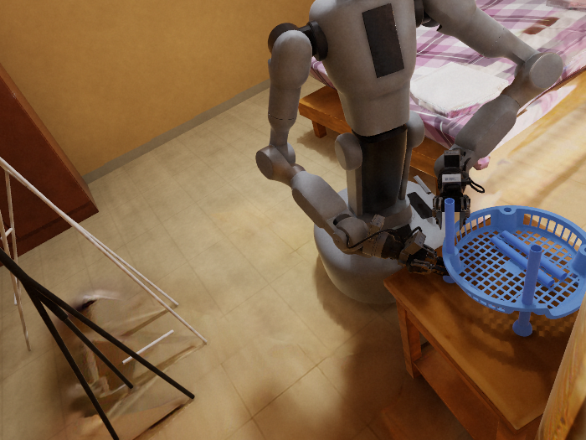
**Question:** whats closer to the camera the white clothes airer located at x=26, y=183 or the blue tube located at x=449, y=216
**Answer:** blue tube

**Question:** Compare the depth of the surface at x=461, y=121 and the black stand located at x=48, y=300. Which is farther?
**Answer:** surface at x=461, y=121

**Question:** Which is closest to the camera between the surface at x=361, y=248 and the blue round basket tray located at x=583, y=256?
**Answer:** blue round basket tray located at x=583, y=256

